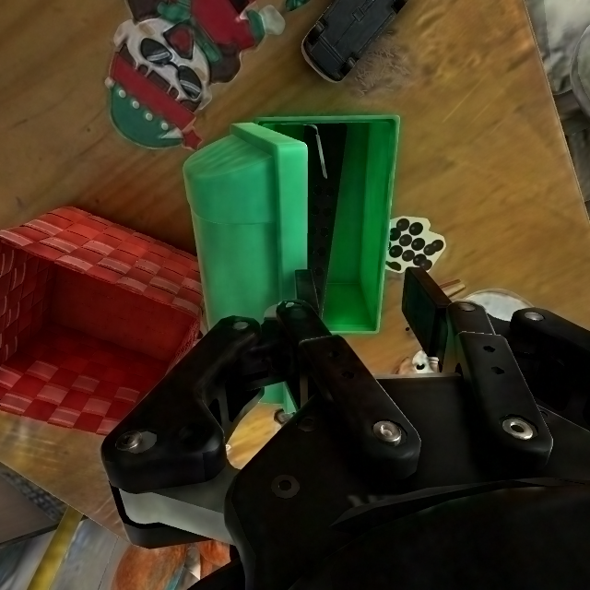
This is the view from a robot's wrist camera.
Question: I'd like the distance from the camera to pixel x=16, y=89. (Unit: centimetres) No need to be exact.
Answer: 25 cm

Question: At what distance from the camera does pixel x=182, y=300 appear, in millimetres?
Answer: 242 mm

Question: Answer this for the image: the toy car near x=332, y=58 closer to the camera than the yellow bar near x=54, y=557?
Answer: yes

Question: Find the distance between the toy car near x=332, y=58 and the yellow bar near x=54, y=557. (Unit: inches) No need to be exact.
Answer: 68 in

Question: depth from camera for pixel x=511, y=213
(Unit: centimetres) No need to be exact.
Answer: 30 cm

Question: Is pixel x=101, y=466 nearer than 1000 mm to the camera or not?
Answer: yes

